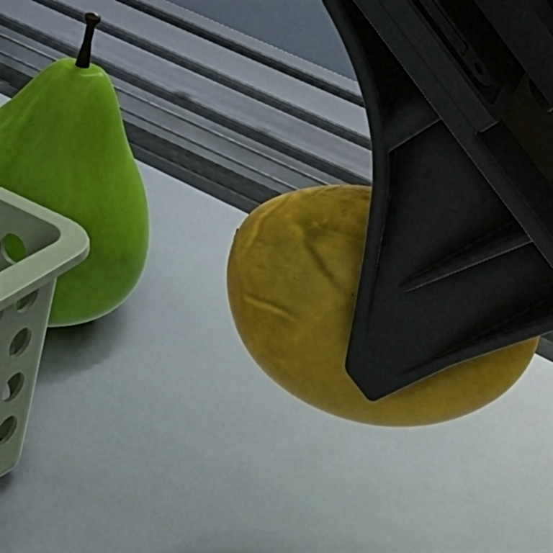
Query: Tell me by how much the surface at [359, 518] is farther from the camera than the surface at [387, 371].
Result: roughly 92 mm
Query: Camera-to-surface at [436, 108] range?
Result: roughly 479 mm
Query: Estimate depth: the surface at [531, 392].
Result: roughly 704 mm
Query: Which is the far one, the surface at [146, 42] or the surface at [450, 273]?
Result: the surface at [146, 42]
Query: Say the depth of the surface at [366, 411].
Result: roughly 554 mm
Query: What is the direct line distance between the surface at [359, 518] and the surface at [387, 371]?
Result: roughly 104 mm
